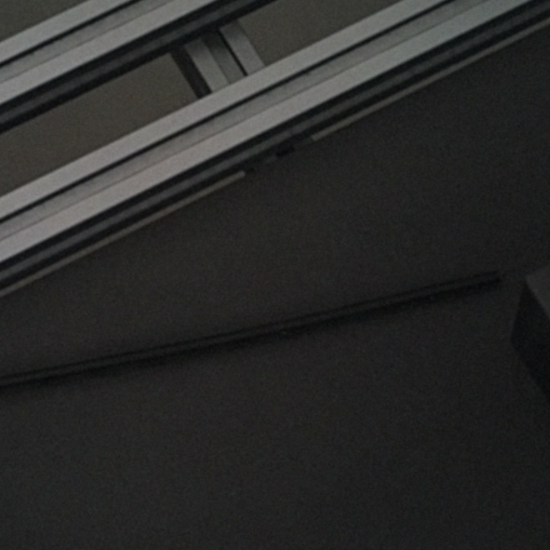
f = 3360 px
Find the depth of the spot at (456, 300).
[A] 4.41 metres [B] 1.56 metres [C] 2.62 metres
B
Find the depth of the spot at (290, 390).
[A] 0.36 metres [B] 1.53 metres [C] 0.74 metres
B
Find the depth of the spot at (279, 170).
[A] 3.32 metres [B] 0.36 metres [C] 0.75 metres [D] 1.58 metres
D
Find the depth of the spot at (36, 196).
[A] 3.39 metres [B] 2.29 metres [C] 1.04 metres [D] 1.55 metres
D
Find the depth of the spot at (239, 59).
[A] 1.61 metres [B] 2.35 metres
A
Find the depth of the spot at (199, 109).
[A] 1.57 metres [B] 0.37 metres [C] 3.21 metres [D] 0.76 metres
A
